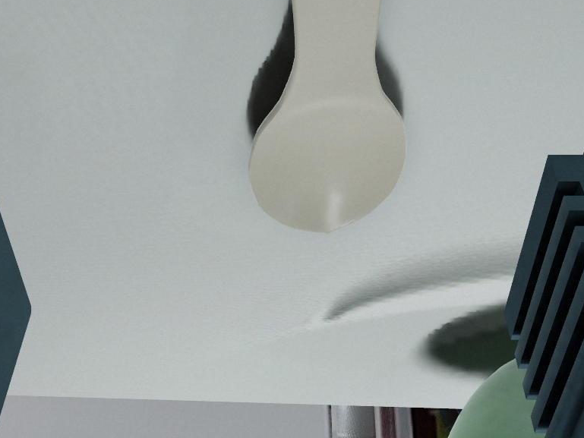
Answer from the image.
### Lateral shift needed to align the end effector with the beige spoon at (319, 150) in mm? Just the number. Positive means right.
9

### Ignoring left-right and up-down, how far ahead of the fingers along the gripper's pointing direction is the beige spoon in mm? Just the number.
85

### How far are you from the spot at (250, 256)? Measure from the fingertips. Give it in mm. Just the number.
171

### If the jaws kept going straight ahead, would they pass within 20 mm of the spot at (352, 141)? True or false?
False.

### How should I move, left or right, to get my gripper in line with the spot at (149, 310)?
left

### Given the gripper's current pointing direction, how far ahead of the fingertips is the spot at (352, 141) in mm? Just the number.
82

